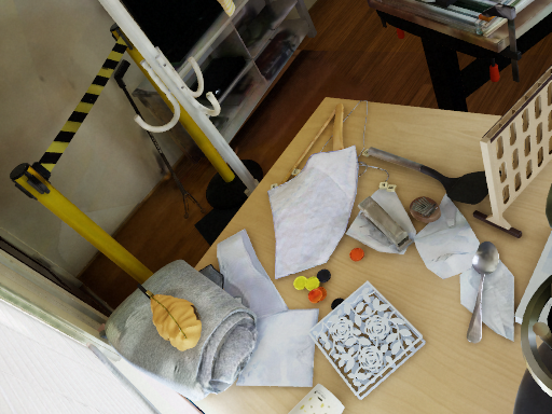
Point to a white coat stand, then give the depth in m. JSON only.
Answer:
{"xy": [149, 54], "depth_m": 1.158}

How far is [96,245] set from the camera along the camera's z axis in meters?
1.581

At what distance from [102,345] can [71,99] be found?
168.7 cm

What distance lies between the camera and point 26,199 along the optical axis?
2324mm

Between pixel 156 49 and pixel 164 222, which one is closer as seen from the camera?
pixel 156 49

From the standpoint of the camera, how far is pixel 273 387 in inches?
34.39

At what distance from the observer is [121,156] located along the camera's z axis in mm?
2638

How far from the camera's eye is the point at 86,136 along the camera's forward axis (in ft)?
8.085

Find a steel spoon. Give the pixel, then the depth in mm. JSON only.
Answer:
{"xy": [484, 253], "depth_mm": 844}

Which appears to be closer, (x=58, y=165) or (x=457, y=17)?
(x=457, y=17)

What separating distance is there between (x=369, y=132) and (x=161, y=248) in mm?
1597

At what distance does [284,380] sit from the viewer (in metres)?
0.863

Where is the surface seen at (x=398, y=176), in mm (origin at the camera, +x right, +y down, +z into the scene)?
(291, -73, 1064)

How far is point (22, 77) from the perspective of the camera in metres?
2.170

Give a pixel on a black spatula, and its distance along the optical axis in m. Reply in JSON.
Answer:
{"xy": [471, 194], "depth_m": 0.904}

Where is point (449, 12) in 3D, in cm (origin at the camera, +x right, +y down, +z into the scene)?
(50.6, -56.9, 130.7)

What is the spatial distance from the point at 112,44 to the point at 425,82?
1.696 meters

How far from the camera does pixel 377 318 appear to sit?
0.867 metres

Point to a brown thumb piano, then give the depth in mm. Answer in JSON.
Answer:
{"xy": [430, 211], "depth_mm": 939}

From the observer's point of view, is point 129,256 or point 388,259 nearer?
point 388,259

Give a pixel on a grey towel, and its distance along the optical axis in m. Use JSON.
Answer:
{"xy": [223, 319], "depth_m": 0.926}

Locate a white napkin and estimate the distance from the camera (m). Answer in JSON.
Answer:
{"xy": [438, 245], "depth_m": 0.873}

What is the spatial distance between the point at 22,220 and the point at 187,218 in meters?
0.844
